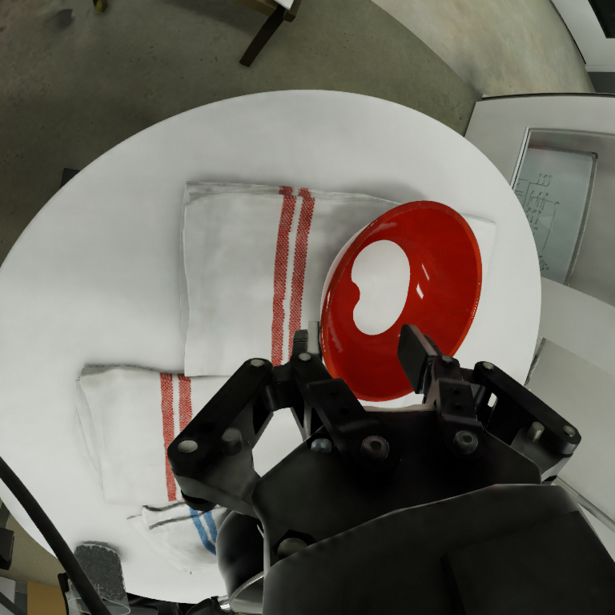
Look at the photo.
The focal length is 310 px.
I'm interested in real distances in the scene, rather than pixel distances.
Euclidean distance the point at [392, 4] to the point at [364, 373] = 1349 millimetres
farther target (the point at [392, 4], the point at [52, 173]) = the point at [392, 4]
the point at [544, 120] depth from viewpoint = 769 millimetres
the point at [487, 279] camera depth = 348 millimetres
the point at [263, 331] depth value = 238 millimetres
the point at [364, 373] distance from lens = 255 millimetres
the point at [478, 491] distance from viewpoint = 39 millimetres
